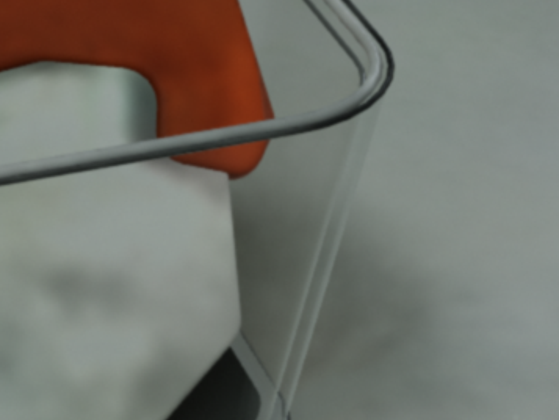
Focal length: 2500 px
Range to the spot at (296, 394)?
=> About 15.2 inches from the camera.
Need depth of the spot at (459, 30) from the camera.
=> Estimated at 19.2 inches.
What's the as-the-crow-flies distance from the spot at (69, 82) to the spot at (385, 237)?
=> Approximately 2.9 inches.
